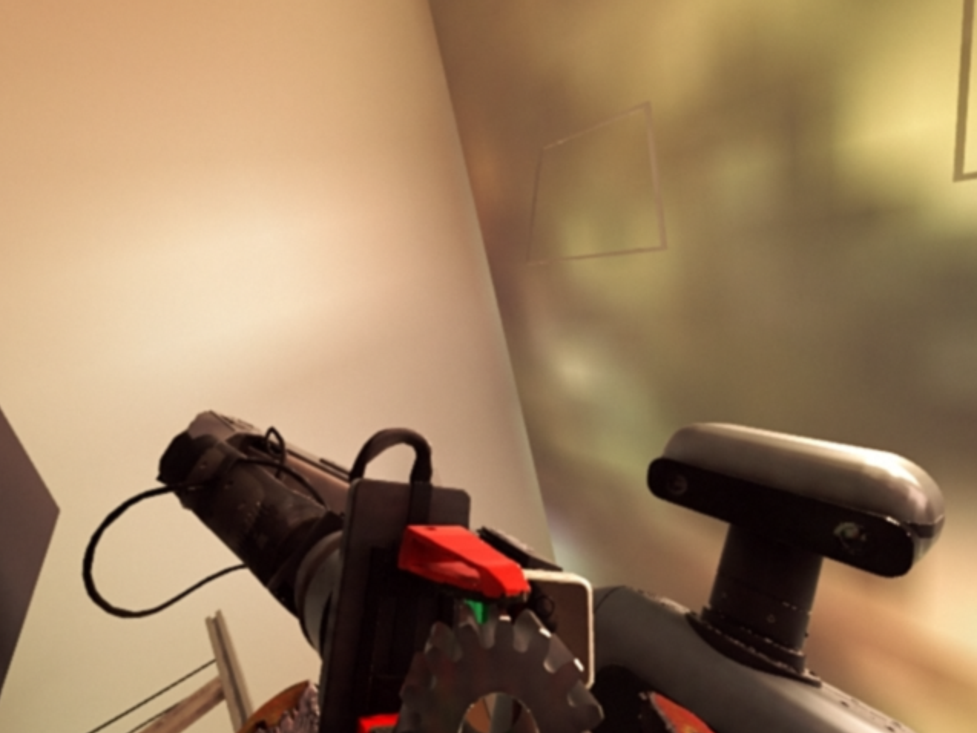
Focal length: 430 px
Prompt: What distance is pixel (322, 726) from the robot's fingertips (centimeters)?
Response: Looks like 9.6 cm.

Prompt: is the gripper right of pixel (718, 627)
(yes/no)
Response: No

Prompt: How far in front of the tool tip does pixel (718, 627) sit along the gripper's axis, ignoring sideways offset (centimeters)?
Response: About 24.7 cm.

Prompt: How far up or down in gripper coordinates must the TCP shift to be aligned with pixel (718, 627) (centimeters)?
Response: Move the gripper 16.1 cm down.

